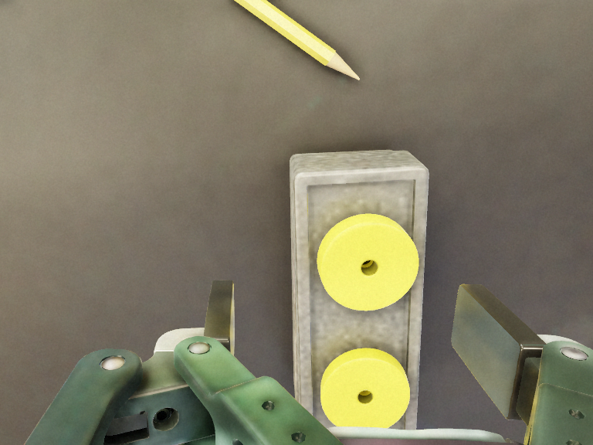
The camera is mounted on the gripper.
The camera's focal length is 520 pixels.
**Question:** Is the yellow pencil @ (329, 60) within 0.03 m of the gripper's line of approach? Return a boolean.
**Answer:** false

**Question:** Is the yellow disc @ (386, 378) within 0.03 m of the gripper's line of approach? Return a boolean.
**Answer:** false

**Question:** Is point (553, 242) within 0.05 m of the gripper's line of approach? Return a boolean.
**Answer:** false

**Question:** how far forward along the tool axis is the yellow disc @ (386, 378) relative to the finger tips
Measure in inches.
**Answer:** The along-axis distance from the fingertips to the yellow disc @ (386, 378) works out to 1.0 in.

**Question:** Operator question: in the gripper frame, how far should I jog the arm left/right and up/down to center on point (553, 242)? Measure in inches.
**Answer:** Aligning the claw with point (553, 242) in the end effector's frame takes 4.7 in right and 0.4 in down.

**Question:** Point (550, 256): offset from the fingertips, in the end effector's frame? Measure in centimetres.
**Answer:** The fingertips will meet point (550, 256) after a gripper-frame move of 11.8 cm right, 1.8 cm down and 9.0 cm forward.

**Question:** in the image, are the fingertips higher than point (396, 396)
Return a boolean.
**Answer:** True.

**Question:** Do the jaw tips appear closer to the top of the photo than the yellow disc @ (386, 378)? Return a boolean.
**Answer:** True.

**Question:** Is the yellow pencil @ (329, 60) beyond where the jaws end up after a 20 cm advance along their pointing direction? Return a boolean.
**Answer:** false

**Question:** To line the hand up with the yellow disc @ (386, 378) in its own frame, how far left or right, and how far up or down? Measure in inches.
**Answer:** The sideways and vertical offset from the gripper's axis to the yellow disc @ (386, 378) is 1.0 in right and 1.8 in down.

